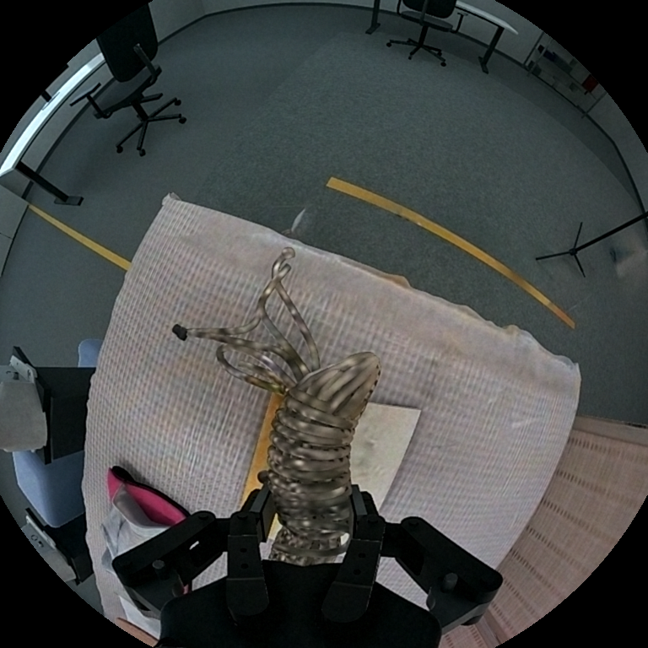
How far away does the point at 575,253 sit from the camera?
3.362 feet

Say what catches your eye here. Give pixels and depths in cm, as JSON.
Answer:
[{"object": "black tripod stand", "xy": [575, 250], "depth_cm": 101.8}, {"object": "pink cloth", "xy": [157, 512], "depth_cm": 21.5}]

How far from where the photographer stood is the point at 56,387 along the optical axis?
0.909 feet

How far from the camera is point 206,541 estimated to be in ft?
0.251

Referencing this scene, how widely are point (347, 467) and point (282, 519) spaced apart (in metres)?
0.057

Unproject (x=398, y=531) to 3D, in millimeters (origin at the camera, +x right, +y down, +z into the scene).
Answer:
(34, 95, 85)

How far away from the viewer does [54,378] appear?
0.297m

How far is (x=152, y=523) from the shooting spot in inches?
7.91

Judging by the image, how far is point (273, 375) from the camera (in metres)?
0.163

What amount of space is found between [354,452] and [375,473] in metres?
0.036

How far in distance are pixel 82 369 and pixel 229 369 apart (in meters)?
0.592

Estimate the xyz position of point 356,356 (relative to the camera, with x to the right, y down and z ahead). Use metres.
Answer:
(0.018, 0.018, 0.139)

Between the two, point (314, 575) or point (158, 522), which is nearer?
point (314, 575)

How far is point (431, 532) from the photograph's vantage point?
74 millimetres

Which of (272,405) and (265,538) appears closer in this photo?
(265,538)

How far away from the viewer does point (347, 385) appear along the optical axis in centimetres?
12.6

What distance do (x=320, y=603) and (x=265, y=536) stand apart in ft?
0.211

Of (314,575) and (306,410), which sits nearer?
(314,575)
